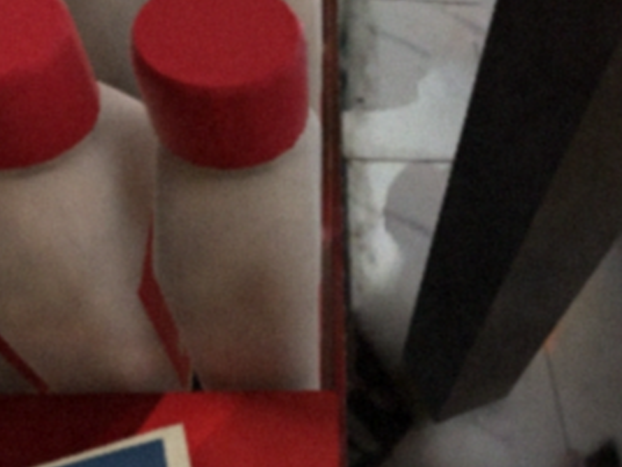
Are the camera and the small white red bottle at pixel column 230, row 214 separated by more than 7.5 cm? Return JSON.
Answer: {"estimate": true}
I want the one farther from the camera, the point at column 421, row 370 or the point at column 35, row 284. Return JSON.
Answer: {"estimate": "point at column 421, row 370"}
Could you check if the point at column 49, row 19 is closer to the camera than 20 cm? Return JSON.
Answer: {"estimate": true}
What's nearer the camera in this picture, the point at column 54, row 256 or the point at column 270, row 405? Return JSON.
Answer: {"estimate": "point at column 54, row 256"}
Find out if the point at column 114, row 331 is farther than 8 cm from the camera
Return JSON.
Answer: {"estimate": true}
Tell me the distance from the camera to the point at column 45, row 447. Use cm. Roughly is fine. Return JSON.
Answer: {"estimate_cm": 17}
